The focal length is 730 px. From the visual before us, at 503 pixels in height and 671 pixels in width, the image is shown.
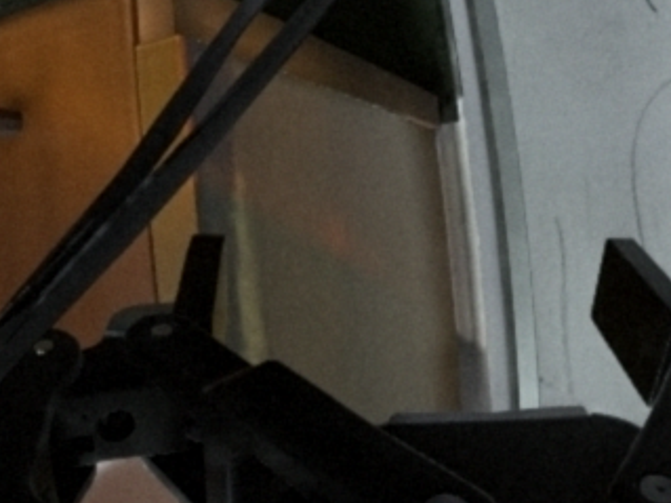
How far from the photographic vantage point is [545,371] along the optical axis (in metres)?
0.640

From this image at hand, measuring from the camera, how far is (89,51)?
21.9cm

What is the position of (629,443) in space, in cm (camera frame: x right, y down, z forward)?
(4.1, 2.7, 9.5)

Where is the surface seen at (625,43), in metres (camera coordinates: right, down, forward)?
(0.258, -0.176, 0.592)

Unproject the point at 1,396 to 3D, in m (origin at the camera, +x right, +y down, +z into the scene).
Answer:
(-0.046, 0.021, 0.093)

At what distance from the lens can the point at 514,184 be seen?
25.04 inches

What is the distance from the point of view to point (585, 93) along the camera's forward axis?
60.9cm

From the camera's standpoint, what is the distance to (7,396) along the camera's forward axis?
9.3cm

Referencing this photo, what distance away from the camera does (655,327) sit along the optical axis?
0.451 ft

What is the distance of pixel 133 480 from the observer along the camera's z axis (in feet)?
0.733

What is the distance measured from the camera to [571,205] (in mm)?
622

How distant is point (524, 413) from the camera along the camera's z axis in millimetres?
104
